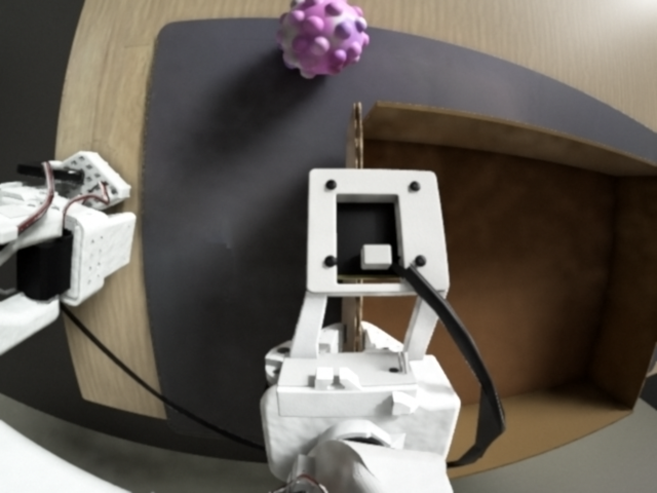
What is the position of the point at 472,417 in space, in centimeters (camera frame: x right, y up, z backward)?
(13.2, -15.7, -25.0)

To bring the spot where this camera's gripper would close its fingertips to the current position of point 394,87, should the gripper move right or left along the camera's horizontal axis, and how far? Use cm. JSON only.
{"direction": "right", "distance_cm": 5.3}

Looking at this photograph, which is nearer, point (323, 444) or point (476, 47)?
point (323, 444)

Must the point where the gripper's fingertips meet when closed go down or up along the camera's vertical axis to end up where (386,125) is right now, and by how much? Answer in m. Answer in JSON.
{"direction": "up", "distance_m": 0.120}

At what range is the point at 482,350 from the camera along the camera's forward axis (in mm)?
262

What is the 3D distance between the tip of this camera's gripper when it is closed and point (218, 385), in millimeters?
158

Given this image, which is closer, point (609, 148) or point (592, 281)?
point (609, 148)

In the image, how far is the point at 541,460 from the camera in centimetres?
116.6

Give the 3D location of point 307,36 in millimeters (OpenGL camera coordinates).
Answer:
(-13, 131, -175)

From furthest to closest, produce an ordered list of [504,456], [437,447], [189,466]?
[189,466], [504,456], [437,447]

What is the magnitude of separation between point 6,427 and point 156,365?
0.897 ft

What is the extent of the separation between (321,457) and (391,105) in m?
0.147

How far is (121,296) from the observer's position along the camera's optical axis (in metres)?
0.253

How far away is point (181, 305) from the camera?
25.7 centimetres

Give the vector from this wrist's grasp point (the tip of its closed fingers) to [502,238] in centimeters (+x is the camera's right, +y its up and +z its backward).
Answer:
(14.6, 5.4, -5.6)

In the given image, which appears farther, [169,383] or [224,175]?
[169,383]

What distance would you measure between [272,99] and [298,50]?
0.186ft

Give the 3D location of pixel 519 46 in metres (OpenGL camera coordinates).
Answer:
(0.188, 0.196, -0.239)

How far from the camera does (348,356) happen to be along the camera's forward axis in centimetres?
10.7

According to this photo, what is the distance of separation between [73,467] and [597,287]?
1.325ft

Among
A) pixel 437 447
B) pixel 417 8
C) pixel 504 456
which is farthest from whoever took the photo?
pixel 417 8

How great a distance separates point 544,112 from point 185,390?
44.4 centimetres

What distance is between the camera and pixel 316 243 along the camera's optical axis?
0.345 ft

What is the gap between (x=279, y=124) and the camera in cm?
23.6

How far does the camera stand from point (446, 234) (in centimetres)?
24.4

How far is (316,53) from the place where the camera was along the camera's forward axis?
18.1 centimetres

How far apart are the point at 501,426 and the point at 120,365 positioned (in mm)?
270
